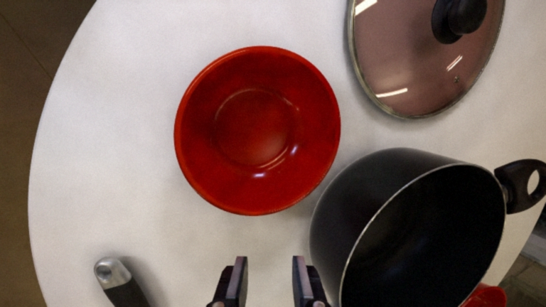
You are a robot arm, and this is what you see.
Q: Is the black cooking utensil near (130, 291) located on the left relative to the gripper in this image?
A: Yep
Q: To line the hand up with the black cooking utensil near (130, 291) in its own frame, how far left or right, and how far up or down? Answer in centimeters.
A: 15.4 cm to the left, 9.3 cm down
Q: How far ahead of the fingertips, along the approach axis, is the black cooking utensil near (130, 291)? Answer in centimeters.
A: 9.5 cm
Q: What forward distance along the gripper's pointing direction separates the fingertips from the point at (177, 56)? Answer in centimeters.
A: 10.7 cm
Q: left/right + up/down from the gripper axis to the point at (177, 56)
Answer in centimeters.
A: 9.2 cm to the left, 15.3 cm up
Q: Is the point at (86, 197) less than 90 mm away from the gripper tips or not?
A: Nope
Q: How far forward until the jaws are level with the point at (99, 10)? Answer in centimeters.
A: 8.4 cm
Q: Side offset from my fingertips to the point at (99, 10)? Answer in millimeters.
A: 148 mm to the left
